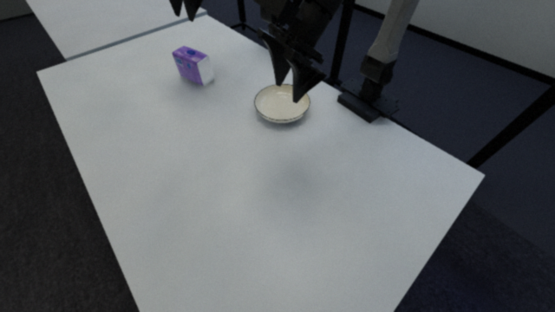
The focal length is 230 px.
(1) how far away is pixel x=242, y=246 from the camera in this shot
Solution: 49.7 cm
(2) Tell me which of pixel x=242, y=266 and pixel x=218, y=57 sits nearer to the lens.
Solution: Pixel x=242, y=266
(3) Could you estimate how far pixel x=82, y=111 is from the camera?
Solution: 77.4 cm
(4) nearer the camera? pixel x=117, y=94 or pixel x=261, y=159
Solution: Pixel x=261, y=159
